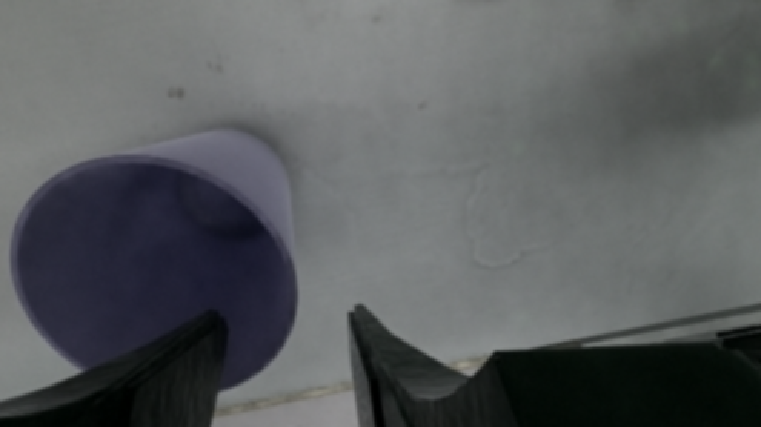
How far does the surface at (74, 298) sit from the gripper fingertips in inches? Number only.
3.1
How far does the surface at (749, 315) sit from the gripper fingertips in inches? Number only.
13.8
